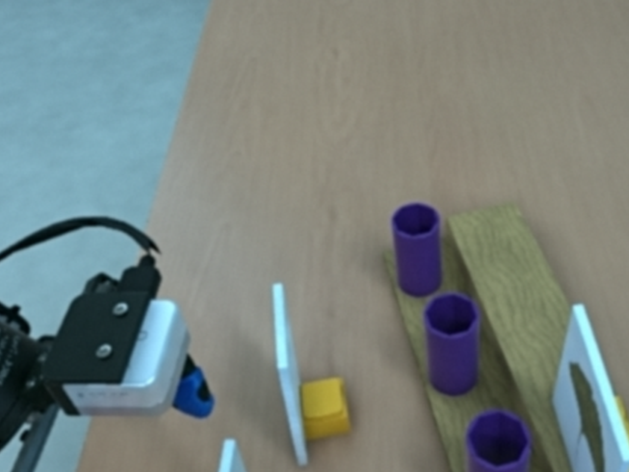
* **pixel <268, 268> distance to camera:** 65.2 cm
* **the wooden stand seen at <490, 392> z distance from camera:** 53.2 cm
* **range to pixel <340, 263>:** 64.4 cm
